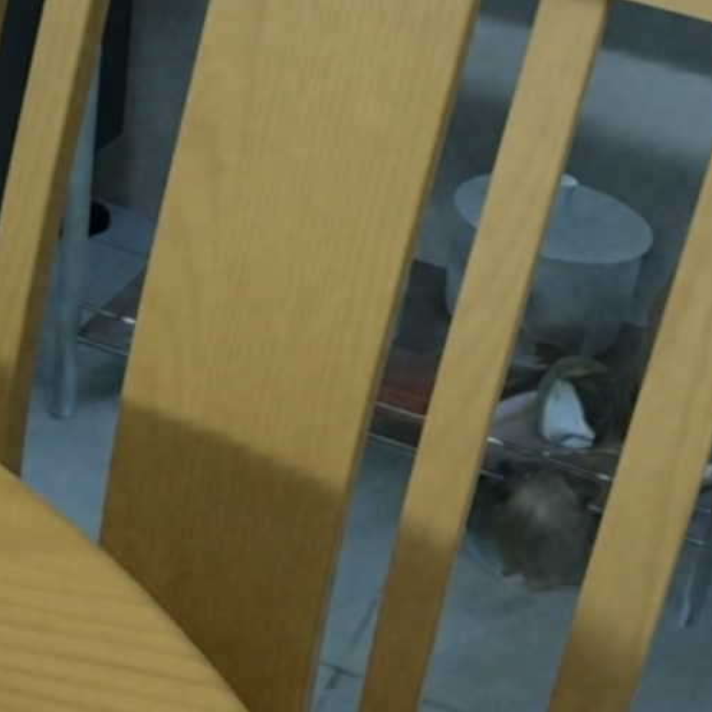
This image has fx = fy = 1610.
[request] So how far away from us is the surface at (695, 397) in this picture? In inches, please. No need to be exact. Answer in a sentence.
[reply] The surface at (695, 397) is at a depth of 24 inches.
[request] So how far away from us is the chair near (275, 302) in this picture? In inches, please. No need to be exact. Answer in a sentence.
[reply] Measured from the camera, the chair near (275, 302) is 26 inches away.
[request] Camera-to-surface at (269, 614) range? In inches, please. No need to be exact. Answer in a sentence.
[reply] From the lens, the surface at (269, 614) is about 28 inches away.
[request] How far away does the surface at (509, 528) sit from the point where this was shot? In inches, please. No need to be exact. Answer in a sentence.
[reply] The scene depth at the surface at (509, 528) is 63 inches.
